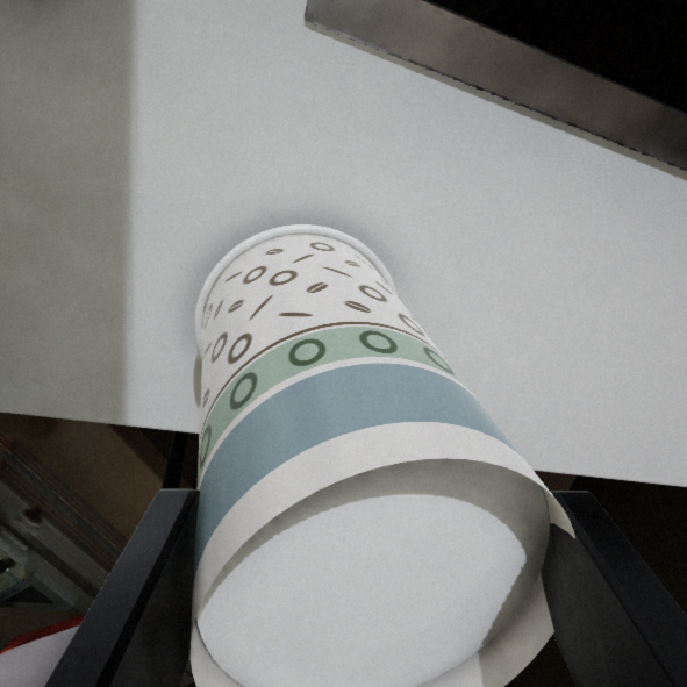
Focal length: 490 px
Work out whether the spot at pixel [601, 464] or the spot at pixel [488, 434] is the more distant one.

The farther one is the spot at pixel [601, 464].

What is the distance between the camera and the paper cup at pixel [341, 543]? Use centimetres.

It's about 7.1 centimeters away.

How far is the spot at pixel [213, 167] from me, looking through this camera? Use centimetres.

Looks like 16.1 centimeters.

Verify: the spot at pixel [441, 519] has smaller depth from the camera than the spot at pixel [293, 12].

Yes

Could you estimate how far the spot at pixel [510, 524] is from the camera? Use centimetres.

I'd estimate 7.7 centimeters.

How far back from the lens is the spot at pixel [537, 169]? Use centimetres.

Estimated at 18.3 centimeters.

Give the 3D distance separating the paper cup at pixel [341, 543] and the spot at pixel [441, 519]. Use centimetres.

The distance is about 1.5 centimeters.

